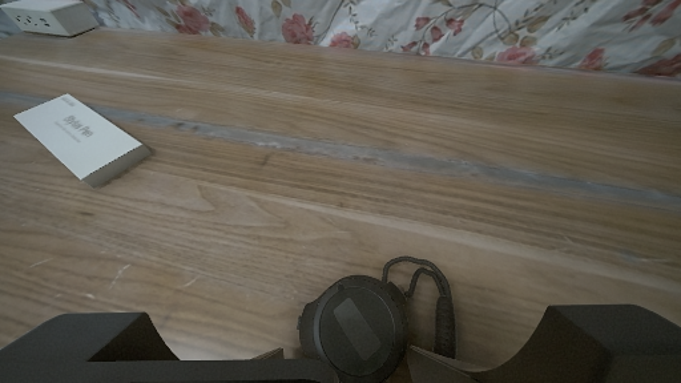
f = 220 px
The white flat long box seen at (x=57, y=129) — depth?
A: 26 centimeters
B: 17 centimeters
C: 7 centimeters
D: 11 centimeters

A

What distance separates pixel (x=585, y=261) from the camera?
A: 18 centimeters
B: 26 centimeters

A

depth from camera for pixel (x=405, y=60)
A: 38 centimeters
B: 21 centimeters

A

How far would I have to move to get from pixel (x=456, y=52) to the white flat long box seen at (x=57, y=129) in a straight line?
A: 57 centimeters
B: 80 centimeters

A

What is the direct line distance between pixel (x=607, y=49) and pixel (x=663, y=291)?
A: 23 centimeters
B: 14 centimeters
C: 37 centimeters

C

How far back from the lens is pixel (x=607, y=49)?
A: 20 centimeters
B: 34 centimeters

B

